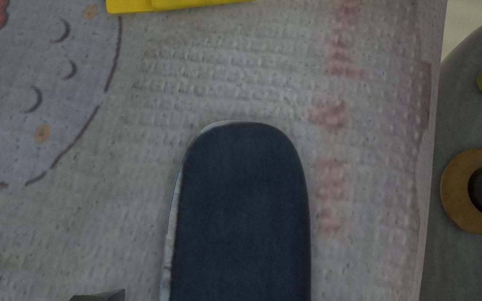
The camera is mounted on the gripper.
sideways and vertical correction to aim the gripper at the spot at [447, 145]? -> Right: 188 mm, then up: 62 mm.
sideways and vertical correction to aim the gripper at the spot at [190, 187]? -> Left: 20 mm, then up: 46 mm.
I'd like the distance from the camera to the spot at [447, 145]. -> ~446 mm.
